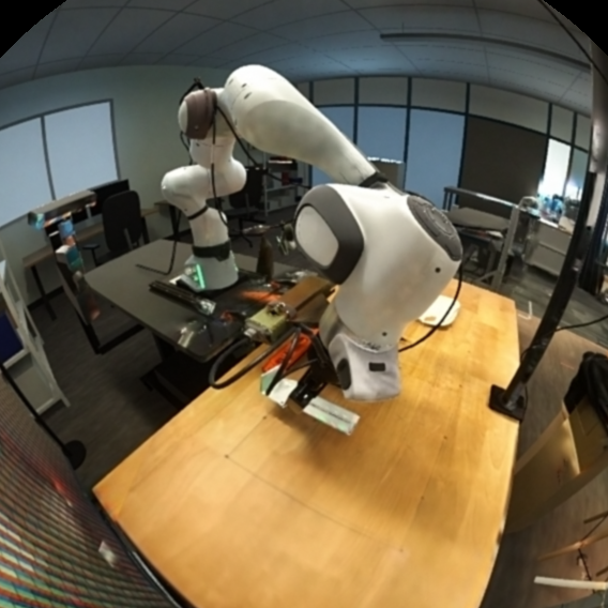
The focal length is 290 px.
depth of point [247, 570]
A. 25.0 cm
B. 46.4 cm
A. 25.0 cm
point [214, 218] further from lens than point [312, 490]
A. Yes
B. No
A. Yes
Camera distance of the white bracket at [345, 414]?
A. 43.1 cm
B. 25.6 cm
A. 43.1 cm
Determine the distance from point [145, 472] to the white bracket at [345, 414].
A. 35.2 cm
B. 16.2 cm
A. 35.2 cm
Is the camera closer to point [329, 519] than to point [423, 363]?
A. Yes
B. No
A. Yes
